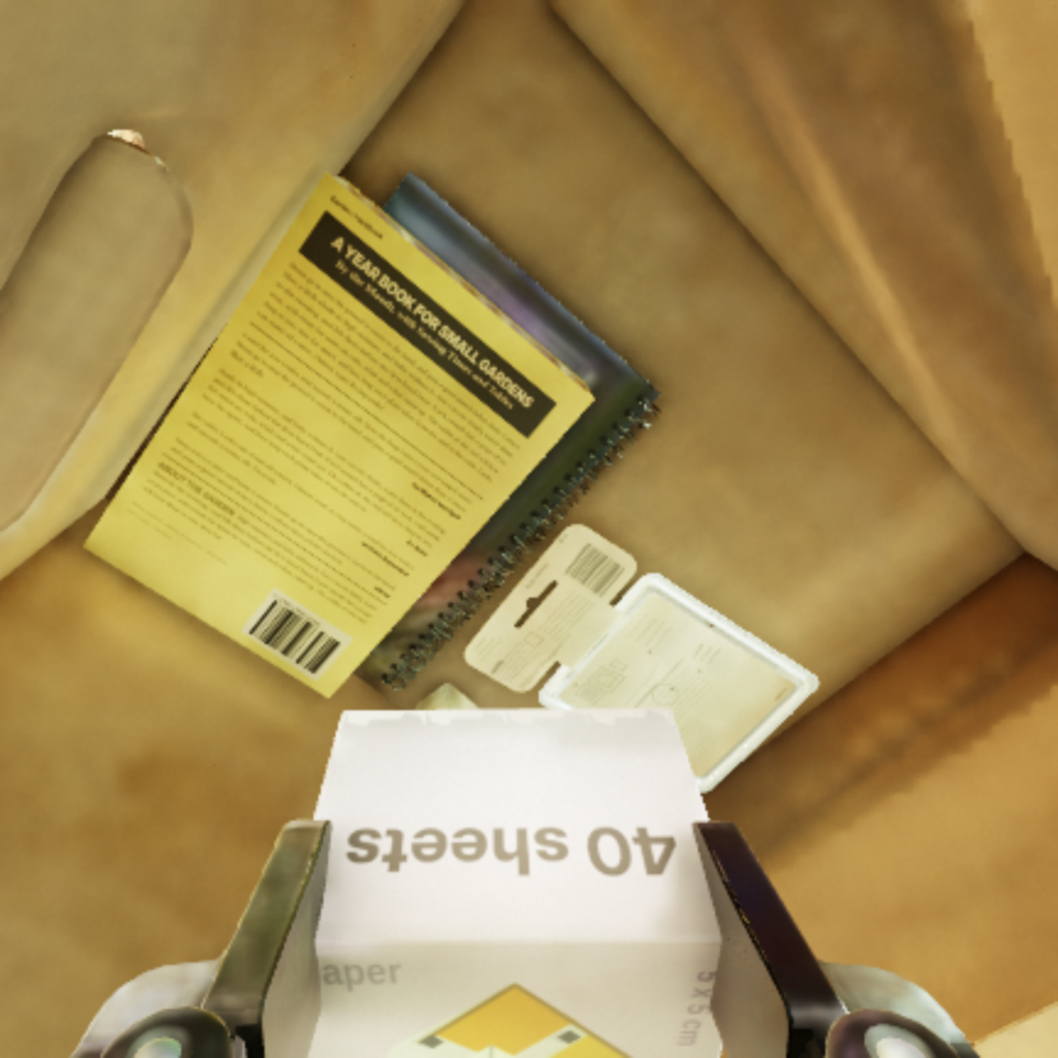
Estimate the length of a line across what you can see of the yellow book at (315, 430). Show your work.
True size ≈ 13.8 cm
Endpoints: (205, 357), (474, 536)
Apparent size = √((474 − 205)² + (536 − 357)²) = 323 px
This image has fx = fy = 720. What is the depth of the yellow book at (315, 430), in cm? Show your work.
Depth = focal length × true size ÷ apparent size = 720 × 13.8 ÷ 323 = 30.8 cm
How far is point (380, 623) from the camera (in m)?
0.35
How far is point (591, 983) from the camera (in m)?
0.10
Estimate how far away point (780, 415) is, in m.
0.35
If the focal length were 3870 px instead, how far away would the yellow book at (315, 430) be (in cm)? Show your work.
Depth = focal length × true size ÷ apparent size = 3870 × 13.8 ÷ 323 = 165.3 cm
